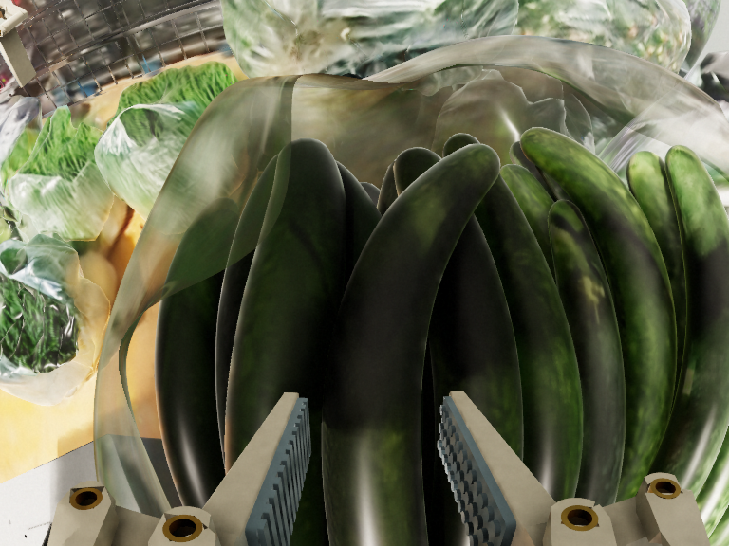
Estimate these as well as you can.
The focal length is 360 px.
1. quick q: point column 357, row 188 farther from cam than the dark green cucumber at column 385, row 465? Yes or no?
yes
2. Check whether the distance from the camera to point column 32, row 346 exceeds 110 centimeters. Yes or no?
no
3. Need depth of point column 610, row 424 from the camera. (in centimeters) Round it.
Close to 14 centimeters.
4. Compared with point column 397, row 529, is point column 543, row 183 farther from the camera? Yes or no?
yes
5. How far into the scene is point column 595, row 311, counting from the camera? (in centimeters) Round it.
It's about 17 centimeters away.
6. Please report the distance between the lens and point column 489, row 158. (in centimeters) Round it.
Around 16 centimeters.
